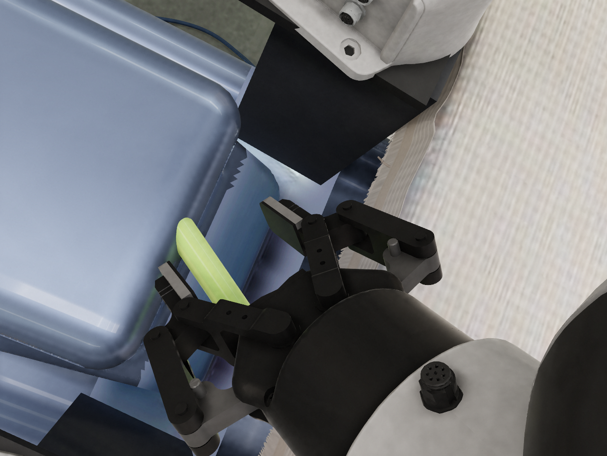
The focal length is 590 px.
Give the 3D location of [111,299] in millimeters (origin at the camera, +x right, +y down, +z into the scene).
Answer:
(-116, 43, 357)

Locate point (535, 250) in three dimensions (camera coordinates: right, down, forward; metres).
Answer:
(0.184, 0.017, 0.469)

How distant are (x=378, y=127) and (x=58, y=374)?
46.8 cm

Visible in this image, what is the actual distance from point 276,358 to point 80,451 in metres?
0.300

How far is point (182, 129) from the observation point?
38.1cm

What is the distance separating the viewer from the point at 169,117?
1.248ft

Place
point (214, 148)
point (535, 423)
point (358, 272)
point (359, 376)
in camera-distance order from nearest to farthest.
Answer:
point (535, 423)
point (359, 376)
point (358, 272)
point (214, 148)

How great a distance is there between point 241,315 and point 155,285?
0.071 metres

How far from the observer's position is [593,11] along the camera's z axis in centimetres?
51.4

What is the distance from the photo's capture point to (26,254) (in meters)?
0.349

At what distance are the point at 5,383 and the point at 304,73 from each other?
492 mm

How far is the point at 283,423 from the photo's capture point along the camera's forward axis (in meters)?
0.209

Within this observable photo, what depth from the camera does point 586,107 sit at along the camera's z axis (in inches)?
19.66

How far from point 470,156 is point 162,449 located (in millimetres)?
417

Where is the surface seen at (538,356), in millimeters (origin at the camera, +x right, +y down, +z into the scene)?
(182, 99, 458)

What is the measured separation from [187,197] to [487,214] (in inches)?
9.20

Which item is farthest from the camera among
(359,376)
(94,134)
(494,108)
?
(494,108)

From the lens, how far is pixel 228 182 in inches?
22.69

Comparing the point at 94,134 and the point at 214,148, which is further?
the point at 214,148

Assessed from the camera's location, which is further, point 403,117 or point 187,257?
point 403,117

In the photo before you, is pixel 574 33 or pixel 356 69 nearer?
pixel 356 69

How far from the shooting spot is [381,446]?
0.163 meters

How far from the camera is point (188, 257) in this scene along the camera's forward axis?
38.0 centimetres
